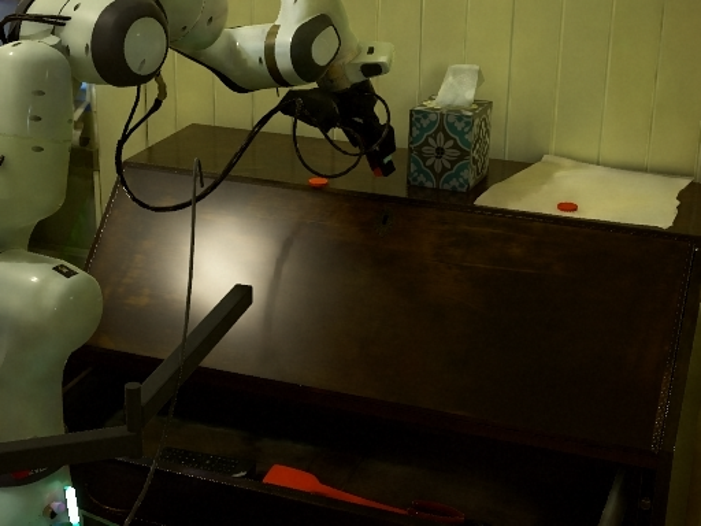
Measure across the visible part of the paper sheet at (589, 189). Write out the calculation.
True size ≈ 28.5 cm
Edge pixels: (506, 179), (677, 200)
Size in pixels = √((677 − 506)² + (200 − 179)²) = 172 px
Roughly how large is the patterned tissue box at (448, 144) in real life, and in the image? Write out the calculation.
True size ≈ 20.5 cm
Edge pixels: (446, 188), (453, 65)
Size in pixels = √((453 − 446)² + (188 − 65)²) = 123 px
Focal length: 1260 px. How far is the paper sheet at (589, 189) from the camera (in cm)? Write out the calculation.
Distance from the camera = focal length × true size ÷ size in pixels = 1260 × 28.5 ÷ 172 = 208.8 cm
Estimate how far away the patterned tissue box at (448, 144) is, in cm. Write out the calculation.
Distance from the camera = focal length × true size ÷ size in pixels = 1260 × 20.5 ÷ 123 = 210.0 cm
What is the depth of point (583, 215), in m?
1.981
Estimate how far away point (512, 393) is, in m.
1.867
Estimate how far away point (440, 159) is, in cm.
207.9
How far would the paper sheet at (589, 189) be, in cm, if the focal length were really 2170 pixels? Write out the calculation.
Distance from the camera = focal length × true size ÷ size in pixels = 2170 × 28.5 ÷ 172 = 359.6 cm
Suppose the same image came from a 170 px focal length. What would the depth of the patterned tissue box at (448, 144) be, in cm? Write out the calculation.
Distance from the camera = focal length × true size ÷ size in pixels = 170 × 20.5 ÷ 123 = 28.3 cm
